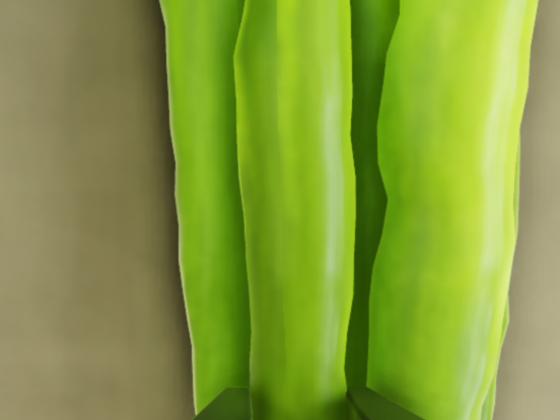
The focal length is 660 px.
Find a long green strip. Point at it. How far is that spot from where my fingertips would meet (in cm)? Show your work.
Where the fingertips would meet: pixel (293, 417), depth ≈ 11.0 cm
Long green strip: pixel (445, 71), depth ≈ 9.2 cm
Ahead = object depth - fingertip depth = 9.2 - 11.0 = -1.8 cm
Right of the fingertips ≈ 1.9 cm
Down from the fingertips ≈ -5.2 cm
Total distance = sqrt(ahead^2 + right^2 + down^2) = sqrt((-1.8)^2 + 1.9^2 + (-5.2)^2) = 5.8 cm
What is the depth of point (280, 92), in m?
0.091
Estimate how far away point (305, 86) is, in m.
0.091
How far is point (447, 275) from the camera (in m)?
0.098
